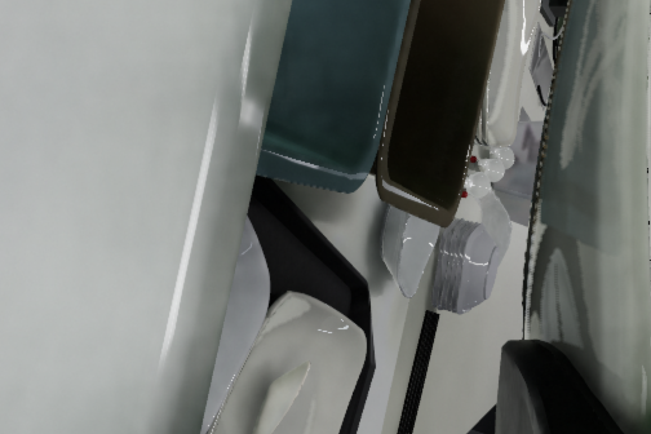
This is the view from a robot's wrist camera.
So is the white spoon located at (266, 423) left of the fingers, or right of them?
left

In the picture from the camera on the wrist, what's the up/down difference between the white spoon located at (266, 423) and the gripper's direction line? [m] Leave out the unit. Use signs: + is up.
-0.246

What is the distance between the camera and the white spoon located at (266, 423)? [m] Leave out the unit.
0.468

